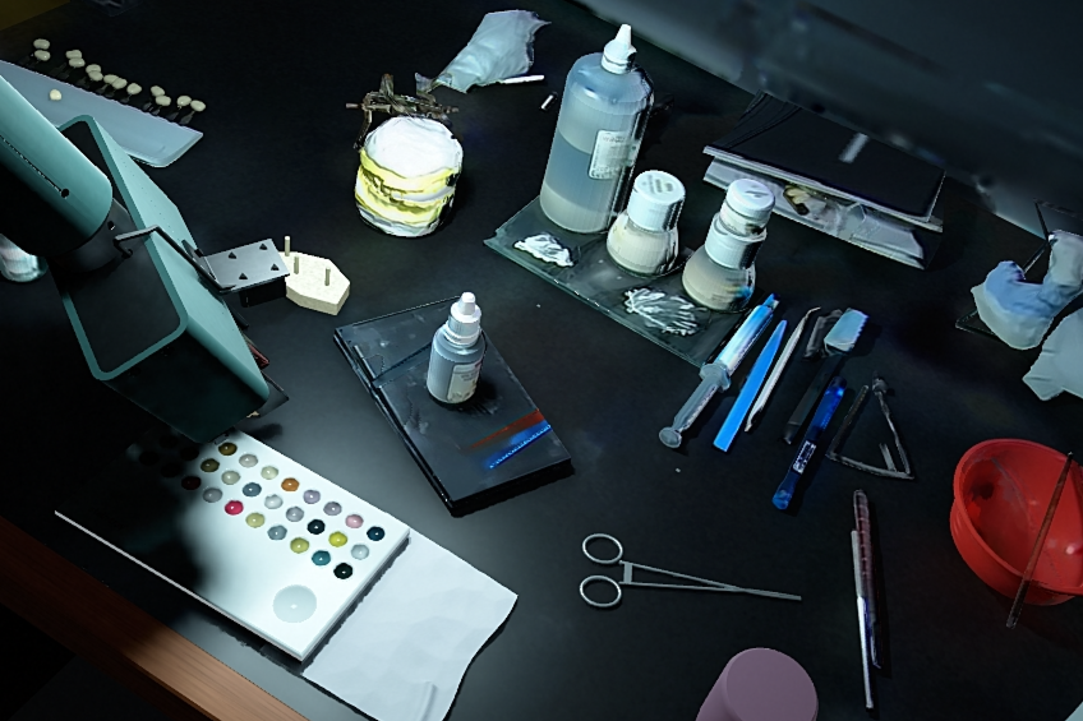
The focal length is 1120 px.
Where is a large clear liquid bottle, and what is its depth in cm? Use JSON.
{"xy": [600, 101], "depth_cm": 73.5}
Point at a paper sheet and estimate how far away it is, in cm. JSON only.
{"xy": [408, 655], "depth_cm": 56.7}
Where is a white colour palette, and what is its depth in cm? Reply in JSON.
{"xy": [282, 587], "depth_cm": 56.7}
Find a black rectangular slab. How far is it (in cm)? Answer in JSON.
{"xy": [455, 440], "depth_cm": 65.4}
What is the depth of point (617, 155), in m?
0.767
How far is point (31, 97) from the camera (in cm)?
76.9
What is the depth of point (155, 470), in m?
0.596
